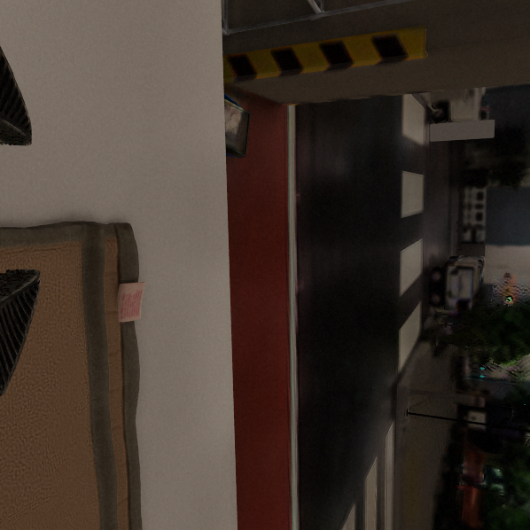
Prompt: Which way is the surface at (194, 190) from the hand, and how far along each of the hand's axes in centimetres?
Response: Right 1.0cm, up 0.9cm, forward 29.9cm.

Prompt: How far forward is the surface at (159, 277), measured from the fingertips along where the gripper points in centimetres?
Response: 24.3cm.

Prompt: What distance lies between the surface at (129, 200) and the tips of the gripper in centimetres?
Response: 21.2cm.

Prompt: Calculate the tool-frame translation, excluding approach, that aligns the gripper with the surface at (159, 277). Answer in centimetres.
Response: Left 1.0cm, down 6.2cm.

